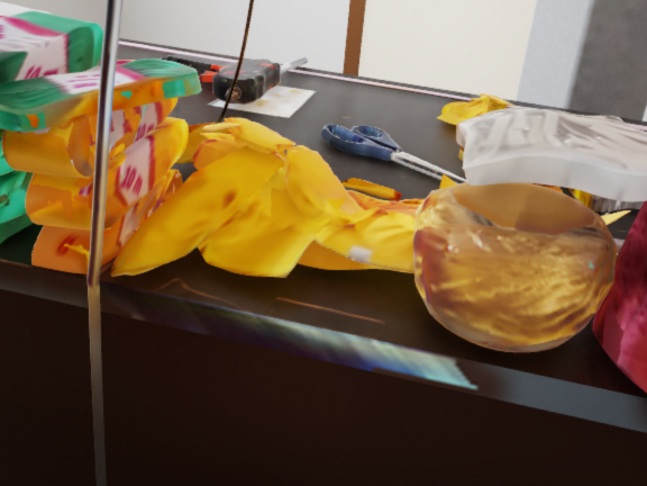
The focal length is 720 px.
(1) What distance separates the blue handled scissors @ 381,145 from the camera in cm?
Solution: 56.3 centimeters
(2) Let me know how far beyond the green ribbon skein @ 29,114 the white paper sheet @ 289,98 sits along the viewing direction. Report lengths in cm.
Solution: 36.3 centimeters
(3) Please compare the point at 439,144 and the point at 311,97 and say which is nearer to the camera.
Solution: the point at 439,144
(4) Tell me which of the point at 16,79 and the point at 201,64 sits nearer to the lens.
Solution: the point at 16,79
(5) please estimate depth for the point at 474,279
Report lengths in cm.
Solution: 31.4 centimeters
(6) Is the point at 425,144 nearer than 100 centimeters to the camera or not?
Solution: yes
